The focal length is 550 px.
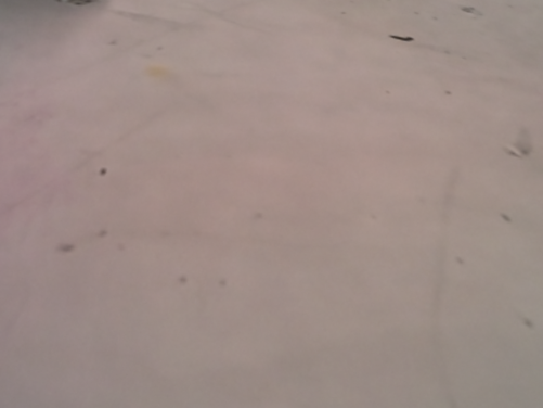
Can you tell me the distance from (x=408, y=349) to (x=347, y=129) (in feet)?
0.146

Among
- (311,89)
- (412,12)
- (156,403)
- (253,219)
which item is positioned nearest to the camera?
(156,403)

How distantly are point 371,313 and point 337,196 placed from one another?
2.1cm

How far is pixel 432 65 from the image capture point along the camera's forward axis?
0.128m

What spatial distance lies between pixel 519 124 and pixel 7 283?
0.330ft

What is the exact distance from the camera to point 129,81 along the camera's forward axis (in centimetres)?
10.4

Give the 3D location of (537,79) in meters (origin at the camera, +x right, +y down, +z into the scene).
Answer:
(0.062, -0.030, 0.131)

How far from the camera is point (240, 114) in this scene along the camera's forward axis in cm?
10.3

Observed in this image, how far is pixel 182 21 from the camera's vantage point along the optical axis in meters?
0.123

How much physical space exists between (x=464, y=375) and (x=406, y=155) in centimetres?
4.2

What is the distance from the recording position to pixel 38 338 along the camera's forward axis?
0.067m

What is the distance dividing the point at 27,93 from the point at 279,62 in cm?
5.2

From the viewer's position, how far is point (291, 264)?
82 mm

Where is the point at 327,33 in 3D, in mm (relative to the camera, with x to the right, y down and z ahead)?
(13, -42, 130)

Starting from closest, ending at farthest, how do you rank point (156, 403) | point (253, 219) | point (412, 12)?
point (156, 403) < point (253, 219) < point (412, 12)

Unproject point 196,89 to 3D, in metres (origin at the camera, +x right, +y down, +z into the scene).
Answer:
(-0.015, -0.023, 0.106)

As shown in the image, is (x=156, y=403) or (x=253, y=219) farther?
(x=253, y=219)

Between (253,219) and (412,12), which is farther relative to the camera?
(412,12)

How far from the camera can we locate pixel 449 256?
8.8cm

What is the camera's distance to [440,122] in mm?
113

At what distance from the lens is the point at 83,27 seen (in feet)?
0.375
